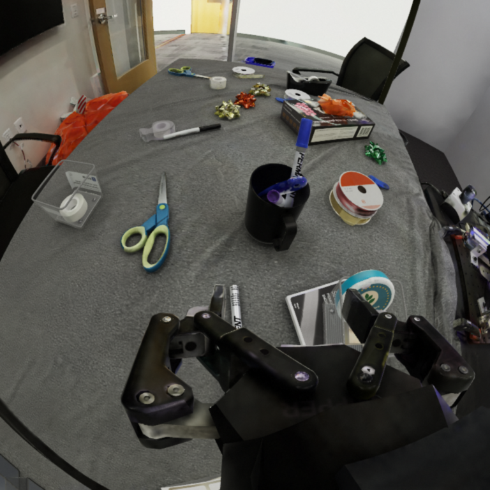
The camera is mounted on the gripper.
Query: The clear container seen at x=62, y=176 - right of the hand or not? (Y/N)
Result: N
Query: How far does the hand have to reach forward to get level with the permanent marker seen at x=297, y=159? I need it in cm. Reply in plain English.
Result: Along the tool axis, the permanent marker seen at x=297, y=159 sits beyond the tool tip by 16.8 cm.
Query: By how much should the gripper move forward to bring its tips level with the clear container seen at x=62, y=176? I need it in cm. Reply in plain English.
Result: The gripper's remaining advance to be level with the clear container seen at x=62, y=176 is 21.7 cm.
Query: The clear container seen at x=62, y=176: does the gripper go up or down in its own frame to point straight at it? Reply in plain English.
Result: In the gripper's own frame, pointing straight at the clear container seen at x=62, y=176 requires the gripper to move up.
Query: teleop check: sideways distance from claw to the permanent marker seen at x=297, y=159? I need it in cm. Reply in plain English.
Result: The lateral move that lines the hand up with the permanent marker seen at x=297, y=159 is 4.3 cm right.
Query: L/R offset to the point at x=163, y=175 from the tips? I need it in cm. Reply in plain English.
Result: The lateral shift required before the jaws line up with the point at x=163, y=175 is 18.4 cm left.
